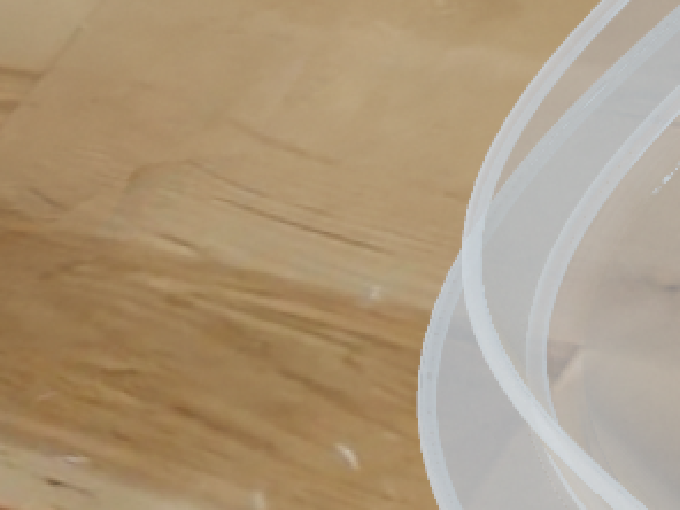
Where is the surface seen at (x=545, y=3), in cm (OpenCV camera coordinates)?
(2.8, -3.5, 50.8)

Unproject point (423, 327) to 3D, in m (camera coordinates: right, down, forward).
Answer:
(0.011, 0.009, 0.472)

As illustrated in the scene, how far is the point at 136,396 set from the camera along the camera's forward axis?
48.7cm

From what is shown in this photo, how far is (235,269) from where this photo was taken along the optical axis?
49.7 cm

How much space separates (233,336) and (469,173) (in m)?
0.038

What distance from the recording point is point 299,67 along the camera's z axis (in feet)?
1.712

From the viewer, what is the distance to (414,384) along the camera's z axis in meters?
0.465

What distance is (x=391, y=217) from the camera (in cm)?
49.0

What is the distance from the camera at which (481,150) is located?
1.613ft

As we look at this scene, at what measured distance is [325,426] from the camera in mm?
467

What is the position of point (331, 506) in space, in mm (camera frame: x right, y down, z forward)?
(-1, 31, 456)

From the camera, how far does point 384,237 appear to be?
48.8 centimetres

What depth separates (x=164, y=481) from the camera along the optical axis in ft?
1.552

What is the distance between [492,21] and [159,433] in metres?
0.077
